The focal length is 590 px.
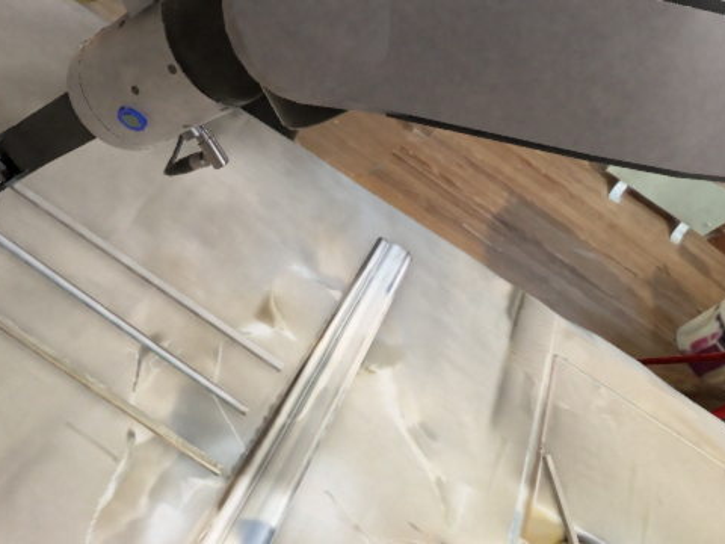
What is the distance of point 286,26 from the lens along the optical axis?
0.181 metres

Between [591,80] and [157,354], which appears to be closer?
[591,80]

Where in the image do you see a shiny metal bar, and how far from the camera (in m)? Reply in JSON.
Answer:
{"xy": [302, 414], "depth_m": 0.371}

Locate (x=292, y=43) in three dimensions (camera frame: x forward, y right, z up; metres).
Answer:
(0.184, -0.022, 0.072)

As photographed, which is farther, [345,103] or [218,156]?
[218,156]

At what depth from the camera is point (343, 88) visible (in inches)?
7.54

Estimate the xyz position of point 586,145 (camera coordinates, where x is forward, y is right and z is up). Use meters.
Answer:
(0.201, 0.074, 0.042)

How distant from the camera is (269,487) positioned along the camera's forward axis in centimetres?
33.4

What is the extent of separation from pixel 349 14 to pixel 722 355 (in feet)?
6.332

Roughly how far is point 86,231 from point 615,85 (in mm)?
323

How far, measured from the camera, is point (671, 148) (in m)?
0.204

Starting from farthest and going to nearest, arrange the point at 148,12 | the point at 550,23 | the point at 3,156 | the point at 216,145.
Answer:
the point at 3,156, the point at 216,145, the point at 148,12, the point at 550,23

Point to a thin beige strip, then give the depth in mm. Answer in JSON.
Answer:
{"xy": [65, 364], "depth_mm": 324}

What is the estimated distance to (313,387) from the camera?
386 millimetres

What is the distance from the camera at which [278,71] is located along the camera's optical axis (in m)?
0.189

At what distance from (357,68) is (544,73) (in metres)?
0.059

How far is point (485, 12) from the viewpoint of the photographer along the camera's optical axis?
0.590 ft

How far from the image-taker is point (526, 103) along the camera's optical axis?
0.636 feet
